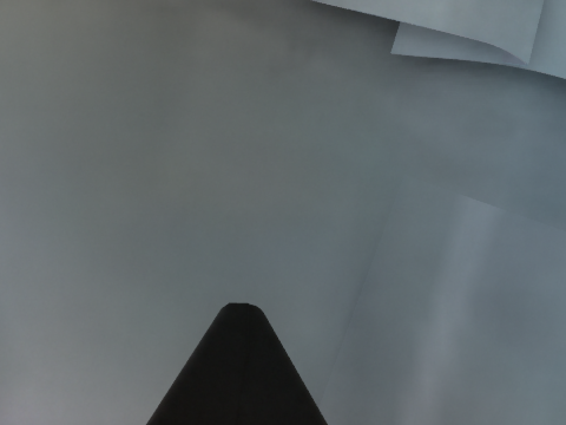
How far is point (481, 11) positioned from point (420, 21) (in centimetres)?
1.1

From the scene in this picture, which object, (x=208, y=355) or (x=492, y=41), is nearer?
(x=208, y=355)

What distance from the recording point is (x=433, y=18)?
0.449ft

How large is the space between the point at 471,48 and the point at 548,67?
0.01 metres

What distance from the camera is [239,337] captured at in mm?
74

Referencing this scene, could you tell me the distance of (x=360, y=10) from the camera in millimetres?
142

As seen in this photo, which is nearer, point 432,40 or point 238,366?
point 238,366

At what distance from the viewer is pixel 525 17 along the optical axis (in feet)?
0.45

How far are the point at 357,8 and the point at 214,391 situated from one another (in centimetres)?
10.0

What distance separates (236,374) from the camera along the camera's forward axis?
6.5 cm

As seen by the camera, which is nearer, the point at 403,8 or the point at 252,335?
the point at 252,335

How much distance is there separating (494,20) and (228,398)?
100 mm

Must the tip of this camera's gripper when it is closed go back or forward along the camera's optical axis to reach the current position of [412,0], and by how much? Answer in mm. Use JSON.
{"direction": "forward", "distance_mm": 48}

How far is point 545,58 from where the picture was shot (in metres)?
0.14

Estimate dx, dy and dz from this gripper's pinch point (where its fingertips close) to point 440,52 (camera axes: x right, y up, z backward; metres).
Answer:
(0.037, 0.049, -0.059)

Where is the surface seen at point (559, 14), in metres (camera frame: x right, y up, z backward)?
(0.054, 0.039, -0.144)

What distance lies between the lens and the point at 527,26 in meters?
0.14

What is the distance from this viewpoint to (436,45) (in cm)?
15.0

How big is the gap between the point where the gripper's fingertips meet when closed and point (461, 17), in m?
0.08

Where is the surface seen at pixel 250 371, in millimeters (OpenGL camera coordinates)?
(-3, -15, -66)

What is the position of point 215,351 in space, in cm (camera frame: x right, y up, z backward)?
(-0.7, -1.4, -7.0)

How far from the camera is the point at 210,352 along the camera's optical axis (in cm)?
7.0
